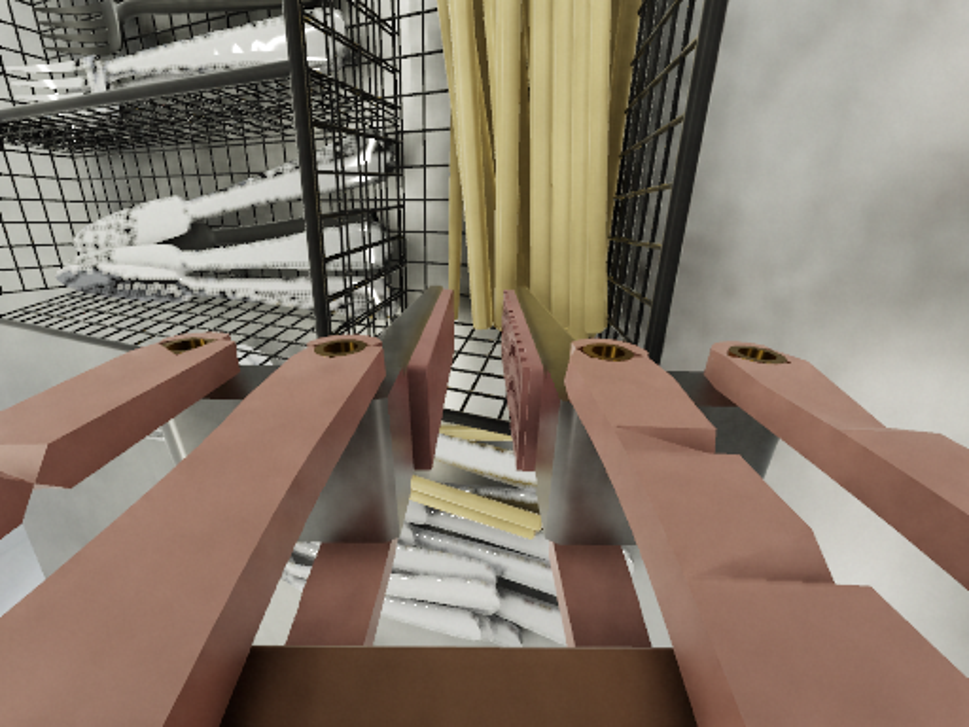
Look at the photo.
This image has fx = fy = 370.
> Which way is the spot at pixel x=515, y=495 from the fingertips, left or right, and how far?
1.5 centimeters to the right
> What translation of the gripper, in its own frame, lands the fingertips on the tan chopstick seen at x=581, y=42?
2.7 centimeters to the right, 7.0 centimeters up and 1.4 centimeters forward
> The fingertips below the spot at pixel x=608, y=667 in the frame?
no
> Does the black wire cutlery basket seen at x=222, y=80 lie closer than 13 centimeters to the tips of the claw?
yes
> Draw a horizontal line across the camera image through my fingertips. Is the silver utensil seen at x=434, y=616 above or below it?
below
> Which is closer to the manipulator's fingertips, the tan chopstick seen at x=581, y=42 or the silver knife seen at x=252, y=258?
the tan chopstick
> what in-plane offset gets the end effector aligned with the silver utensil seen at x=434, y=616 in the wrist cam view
2.3 centimeters to the left and 15.4 centimeters down
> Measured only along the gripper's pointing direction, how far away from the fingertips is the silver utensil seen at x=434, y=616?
roughly 1.6 centimeters
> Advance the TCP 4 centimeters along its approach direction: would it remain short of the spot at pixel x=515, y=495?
no
